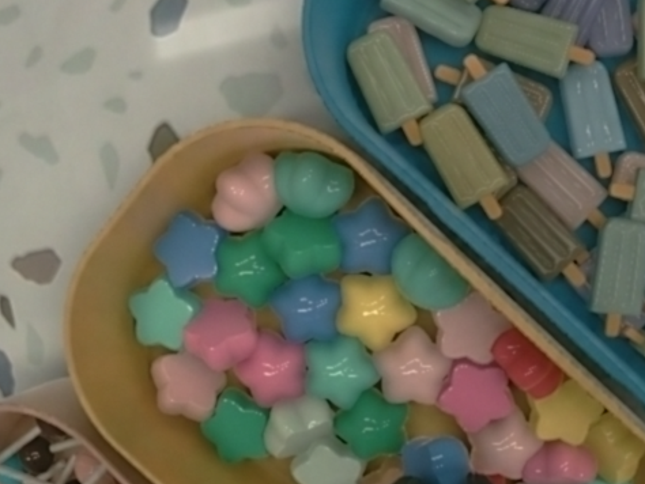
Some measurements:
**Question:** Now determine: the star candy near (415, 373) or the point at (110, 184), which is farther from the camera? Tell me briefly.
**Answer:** The point at (110, 184), by depth.

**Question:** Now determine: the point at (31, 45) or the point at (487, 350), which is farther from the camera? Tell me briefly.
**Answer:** The point at (31, 45), by depth.

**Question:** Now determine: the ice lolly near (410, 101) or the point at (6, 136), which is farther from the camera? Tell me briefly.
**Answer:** The point at (6, 136), by depth.

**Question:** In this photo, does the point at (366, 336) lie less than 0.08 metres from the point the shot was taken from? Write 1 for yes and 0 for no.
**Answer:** 0

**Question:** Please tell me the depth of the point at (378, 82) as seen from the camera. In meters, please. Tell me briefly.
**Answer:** It's roughly 0.185 metres from the lens.

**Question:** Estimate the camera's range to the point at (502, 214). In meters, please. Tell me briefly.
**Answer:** 0.188 metres from the camera.

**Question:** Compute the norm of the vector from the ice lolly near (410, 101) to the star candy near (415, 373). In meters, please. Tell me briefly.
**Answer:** I'd say 0.076 metres.

